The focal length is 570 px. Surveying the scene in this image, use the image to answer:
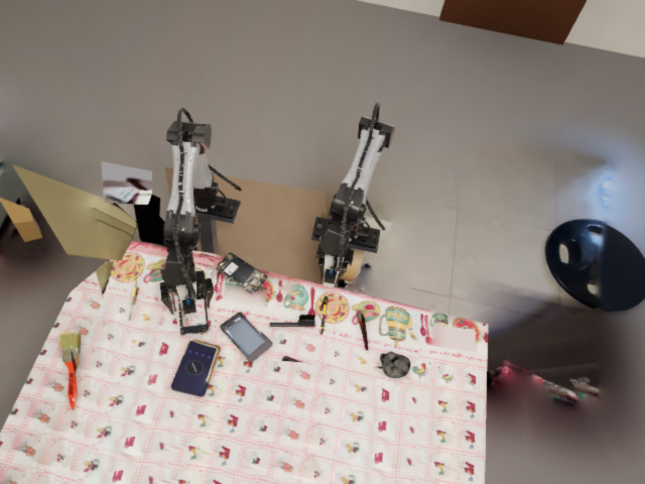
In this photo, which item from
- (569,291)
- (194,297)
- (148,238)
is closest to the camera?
(194,297)

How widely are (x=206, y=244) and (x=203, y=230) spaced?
8.4cm

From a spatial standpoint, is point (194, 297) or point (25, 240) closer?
point (194, 297)

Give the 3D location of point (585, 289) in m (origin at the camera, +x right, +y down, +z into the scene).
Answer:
(1.252, 0.228, 2.727)

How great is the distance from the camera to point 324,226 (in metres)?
1.805

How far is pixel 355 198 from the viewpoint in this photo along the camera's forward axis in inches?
58.01

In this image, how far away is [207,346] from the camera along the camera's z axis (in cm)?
156.4

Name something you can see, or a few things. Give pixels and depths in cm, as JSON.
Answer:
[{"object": "orange paint brush", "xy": [74, 343], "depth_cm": 153.1}, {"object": "smartphone", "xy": [206, 357], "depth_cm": 154.7}]

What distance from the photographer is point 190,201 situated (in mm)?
1399

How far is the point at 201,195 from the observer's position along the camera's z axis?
1698mm

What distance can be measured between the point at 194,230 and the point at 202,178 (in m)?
0.266

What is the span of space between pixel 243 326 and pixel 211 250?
0.472 metres

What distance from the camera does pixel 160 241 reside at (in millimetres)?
1925

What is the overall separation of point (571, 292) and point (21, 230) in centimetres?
234.5

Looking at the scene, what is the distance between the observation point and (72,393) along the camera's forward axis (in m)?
1.459

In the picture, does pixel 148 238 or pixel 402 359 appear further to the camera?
pixel 148 238

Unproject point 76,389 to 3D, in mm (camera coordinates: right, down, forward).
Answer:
(-632, 379, 1466)

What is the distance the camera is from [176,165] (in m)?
1.391
